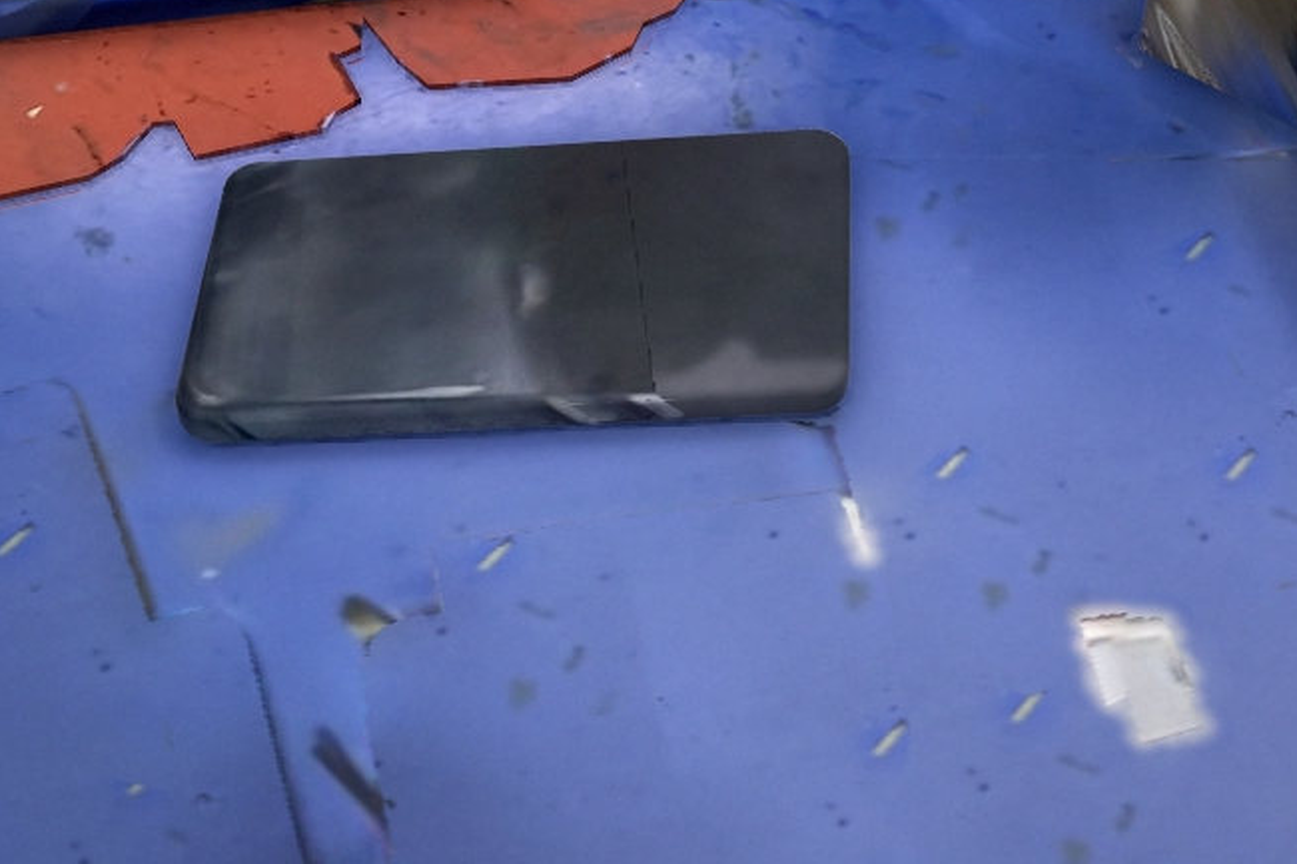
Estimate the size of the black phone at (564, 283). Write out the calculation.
Actual size ≈ 13.8 cm
Opposite edges: (197, 301), (850, 269)
Size in pixels = √((850 - 197)² + (301 - 269)²) = 654 px
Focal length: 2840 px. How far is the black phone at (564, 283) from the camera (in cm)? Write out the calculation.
Distance = focal length · actual size / size in pixels = 2840 · 13.8 / 654 = 59.9 cm
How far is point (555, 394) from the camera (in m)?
0.584
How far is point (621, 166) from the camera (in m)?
0.623
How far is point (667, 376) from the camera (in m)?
0.587
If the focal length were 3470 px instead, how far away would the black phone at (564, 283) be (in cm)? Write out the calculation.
Distance = focal length · actual size / size in pixels = 3470 · 13.8 / 654 = 73.2 cm
